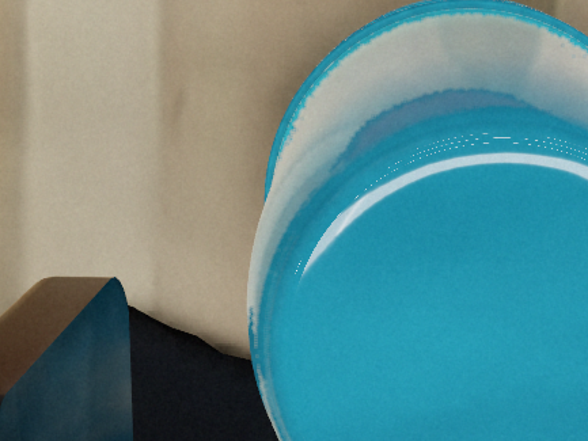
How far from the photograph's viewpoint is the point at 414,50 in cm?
18.9

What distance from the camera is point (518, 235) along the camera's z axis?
145 mm

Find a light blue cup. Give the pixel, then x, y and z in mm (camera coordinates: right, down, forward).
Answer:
[499,175], at (21, -5, 144)

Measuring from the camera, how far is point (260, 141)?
0.922 ft

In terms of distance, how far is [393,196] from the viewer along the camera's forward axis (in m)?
0.145

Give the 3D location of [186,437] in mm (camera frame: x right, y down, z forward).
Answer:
(-21, 43, 279)

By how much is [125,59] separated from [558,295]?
15.4 cm

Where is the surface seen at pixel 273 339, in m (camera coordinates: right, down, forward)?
(-0.002, 0.013, 0.148)

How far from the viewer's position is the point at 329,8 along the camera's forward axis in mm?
275

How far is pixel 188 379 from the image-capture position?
0.921 feet

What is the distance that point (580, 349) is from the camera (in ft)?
0.480

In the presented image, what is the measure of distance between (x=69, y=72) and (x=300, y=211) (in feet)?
0.473

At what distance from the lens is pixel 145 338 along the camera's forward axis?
0.927ft
